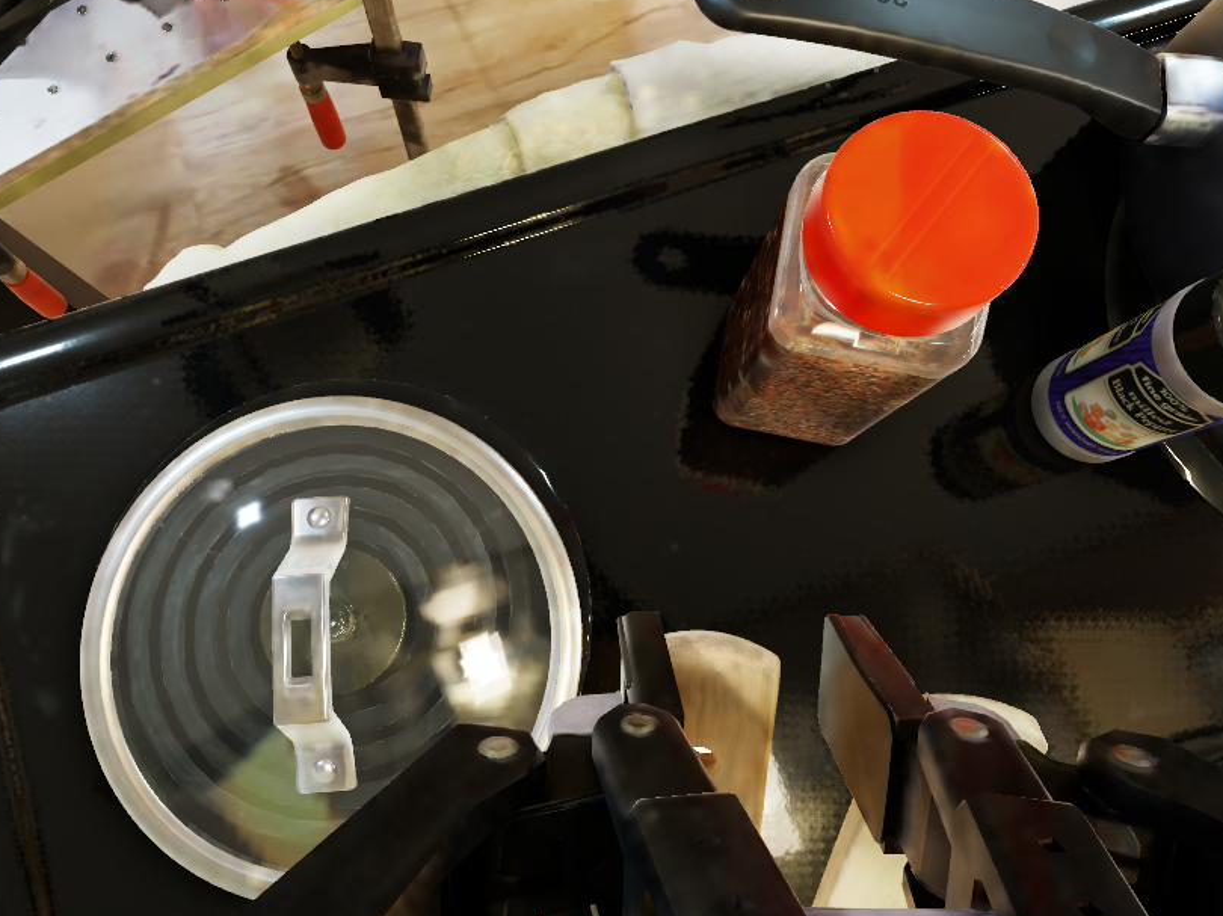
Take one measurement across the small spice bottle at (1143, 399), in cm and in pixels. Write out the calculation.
Real size ≈ 4.2 cm
Edge pixels: (1108, 332), (1165, 440)
Size in pixels = √((1165 − 1108)² + (440 − 332)²) = 122 px
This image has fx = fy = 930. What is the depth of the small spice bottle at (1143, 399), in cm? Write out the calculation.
Depth = focal length × real size ÷ size in pixels = 930 × 4.2 ÷ 122 = 32.0 cm
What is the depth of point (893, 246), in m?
0.23
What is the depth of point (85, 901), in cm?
32.7
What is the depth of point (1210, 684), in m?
0.36
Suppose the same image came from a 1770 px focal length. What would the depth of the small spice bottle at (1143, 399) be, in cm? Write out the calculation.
Depth = focal length × real size ÷ size in pixels = 1770 × 4.2 ÷ 122 = 60.9 cm
